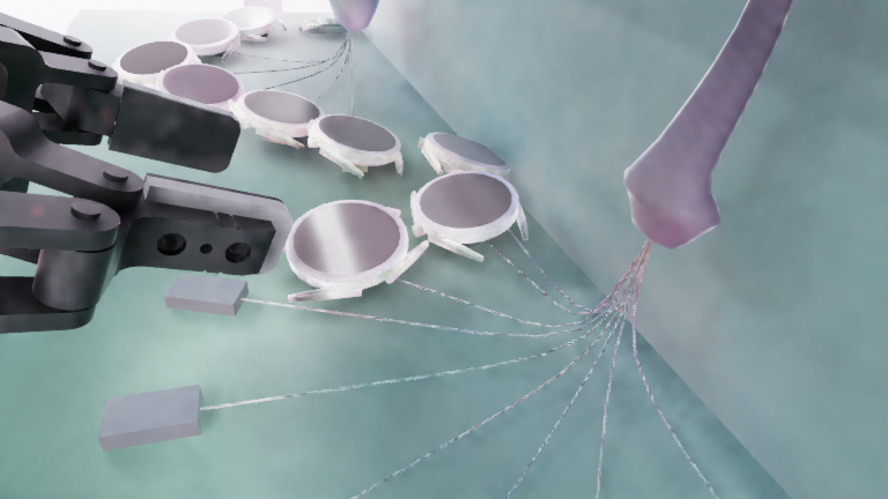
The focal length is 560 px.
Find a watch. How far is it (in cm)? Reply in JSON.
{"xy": [342, 244], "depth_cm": 20.7}
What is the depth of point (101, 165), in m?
0.125
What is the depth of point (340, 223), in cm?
21.6
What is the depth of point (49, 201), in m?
0.105
